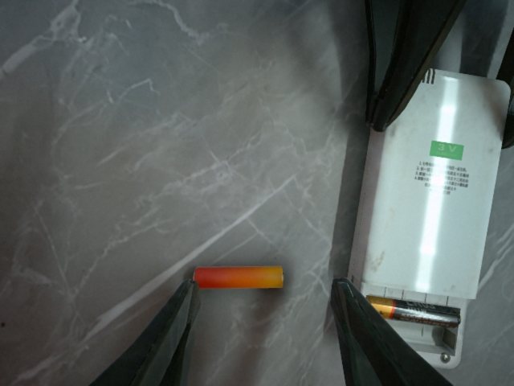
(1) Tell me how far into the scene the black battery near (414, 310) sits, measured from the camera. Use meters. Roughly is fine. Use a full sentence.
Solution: The camera is separated from the black battery near (414, 310) by 0.11 m.
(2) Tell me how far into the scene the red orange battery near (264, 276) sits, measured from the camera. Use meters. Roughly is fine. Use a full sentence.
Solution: The camera is separated from the red orange battery near (264, 276) by 0.11 m.
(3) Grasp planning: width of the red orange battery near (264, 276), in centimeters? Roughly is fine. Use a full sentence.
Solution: To fit around the red orange battery near (264, 276), the fingers should spread 1 cm.
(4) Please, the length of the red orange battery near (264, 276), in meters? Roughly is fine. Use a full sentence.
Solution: Lengthwise, the red orange battery near (264, 276) comes in at around 0.04 m.
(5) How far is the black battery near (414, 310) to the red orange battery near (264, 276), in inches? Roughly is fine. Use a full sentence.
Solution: A string stretched from the black battery near (414, 310) to the red orange battery near (264, 276) would measure 3 in.
